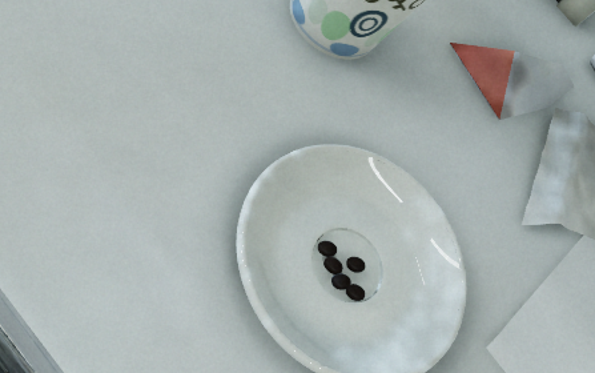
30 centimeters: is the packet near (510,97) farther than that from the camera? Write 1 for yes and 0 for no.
1
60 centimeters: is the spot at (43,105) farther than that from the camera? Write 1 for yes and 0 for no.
0
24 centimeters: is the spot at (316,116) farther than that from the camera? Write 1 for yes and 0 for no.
1
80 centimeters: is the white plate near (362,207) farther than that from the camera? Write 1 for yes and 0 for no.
0
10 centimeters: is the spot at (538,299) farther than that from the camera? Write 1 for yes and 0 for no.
1
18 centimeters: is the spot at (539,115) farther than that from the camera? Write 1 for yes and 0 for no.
1
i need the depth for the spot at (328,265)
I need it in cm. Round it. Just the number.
32
